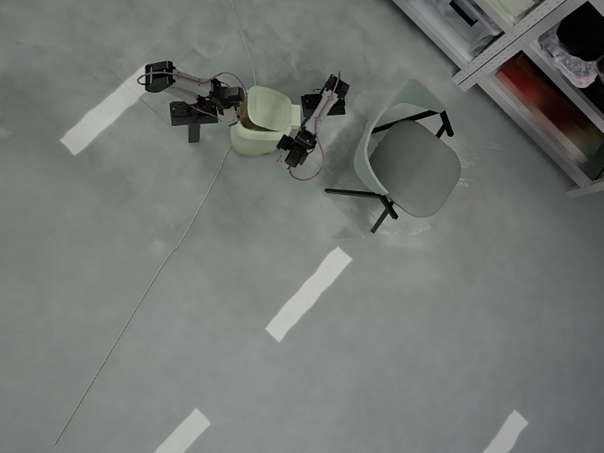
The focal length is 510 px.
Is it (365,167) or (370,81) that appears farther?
(370,81)

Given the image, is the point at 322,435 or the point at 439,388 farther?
the point at 439,388

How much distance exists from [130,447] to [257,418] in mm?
618

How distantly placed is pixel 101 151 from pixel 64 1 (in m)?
0.82

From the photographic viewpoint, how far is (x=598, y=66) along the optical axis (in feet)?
8.15

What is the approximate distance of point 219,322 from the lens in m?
2.61

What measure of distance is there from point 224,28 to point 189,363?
181.0 centimetres

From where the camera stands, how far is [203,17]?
280.9 centimetres

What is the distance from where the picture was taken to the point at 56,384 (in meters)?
2.41

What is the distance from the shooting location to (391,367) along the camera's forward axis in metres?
2.77

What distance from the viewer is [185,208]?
2.65 m

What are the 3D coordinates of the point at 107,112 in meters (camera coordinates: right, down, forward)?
(-1.004, -0.590, 2.631)

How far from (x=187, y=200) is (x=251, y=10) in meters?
1.15

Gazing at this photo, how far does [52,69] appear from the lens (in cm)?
260.0

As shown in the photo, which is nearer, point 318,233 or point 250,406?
point 250,406

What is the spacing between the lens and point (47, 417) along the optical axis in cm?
238.6

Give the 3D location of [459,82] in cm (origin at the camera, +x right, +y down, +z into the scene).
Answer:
(94.7, -86.6, 306.1)
